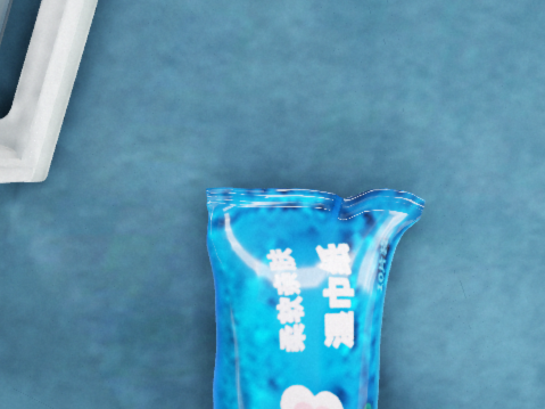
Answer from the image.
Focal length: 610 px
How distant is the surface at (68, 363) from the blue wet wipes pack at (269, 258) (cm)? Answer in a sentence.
The blue wet wipes pack at (269, 258) and the surface at (68, 363) sit about 8.4 cm from each other.
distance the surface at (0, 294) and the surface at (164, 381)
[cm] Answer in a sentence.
The distance separating the surface at (0, 294) and the surface at (164, 381) is roughly 6.1 cm.
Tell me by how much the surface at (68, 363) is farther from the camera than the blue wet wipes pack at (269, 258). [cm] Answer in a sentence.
Compared with the blue wet wipes pack at (269, 258), the surface at (68, 363) is farther from the lens by 3.2 cm.
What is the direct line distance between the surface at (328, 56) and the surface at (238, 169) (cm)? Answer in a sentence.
The real-world distance between the surface at (328, 56) and the surface at (238, 169) is approximately 4.6 cm.
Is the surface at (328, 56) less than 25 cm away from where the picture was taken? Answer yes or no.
Yes.
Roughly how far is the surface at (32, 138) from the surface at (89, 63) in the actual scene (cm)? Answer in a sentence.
As the crow flies, the surface at (32, 138) to the surface at (89, 63) is 3.1 cm.
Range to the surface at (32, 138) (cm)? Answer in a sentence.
The z-distance from the camera to the surface at (32, 138) is 18.7 cm.
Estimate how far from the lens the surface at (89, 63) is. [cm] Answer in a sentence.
The distance between the camera and the surface at (89, 63) comes out to 19.7 cm.
